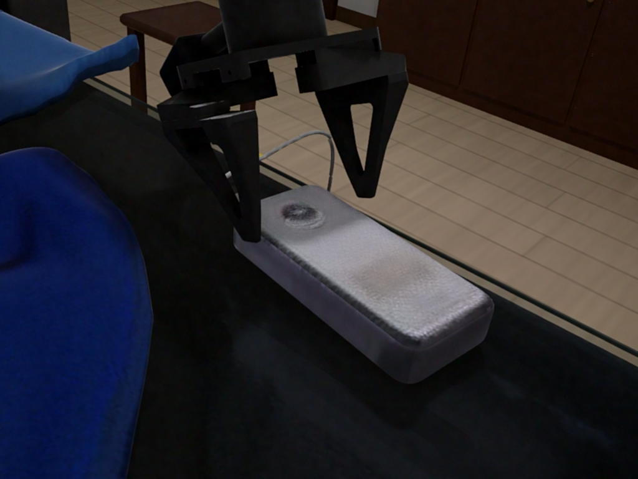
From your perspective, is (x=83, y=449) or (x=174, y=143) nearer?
(x=83, y=449)

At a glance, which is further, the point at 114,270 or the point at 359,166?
the point at 359,166

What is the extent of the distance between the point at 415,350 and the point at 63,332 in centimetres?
16.1

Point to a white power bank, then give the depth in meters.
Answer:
[329,257], 0.381 meters

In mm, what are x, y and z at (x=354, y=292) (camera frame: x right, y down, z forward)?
(19, 28, 357)

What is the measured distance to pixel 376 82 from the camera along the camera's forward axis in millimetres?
402

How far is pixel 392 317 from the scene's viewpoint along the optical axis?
34.3 cm

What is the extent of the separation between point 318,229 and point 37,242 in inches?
6.09

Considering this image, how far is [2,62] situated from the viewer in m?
0.63

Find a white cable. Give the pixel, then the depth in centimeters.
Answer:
[290,142], 54.4 centimeters

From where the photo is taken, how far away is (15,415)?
264mm

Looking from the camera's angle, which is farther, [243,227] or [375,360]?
[243,227]

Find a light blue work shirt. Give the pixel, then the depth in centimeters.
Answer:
(23, 57), 64.7 centimeters

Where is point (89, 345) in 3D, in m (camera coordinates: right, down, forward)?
(-0.100, 0.046, 0.296)

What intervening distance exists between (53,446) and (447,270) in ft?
0.72

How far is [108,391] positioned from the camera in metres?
0.28

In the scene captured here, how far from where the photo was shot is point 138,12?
196.9 centimetres

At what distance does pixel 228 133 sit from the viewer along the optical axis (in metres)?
0.33

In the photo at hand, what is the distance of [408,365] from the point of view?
1.091ft

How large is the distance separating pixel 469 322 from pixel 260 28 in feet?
0.61
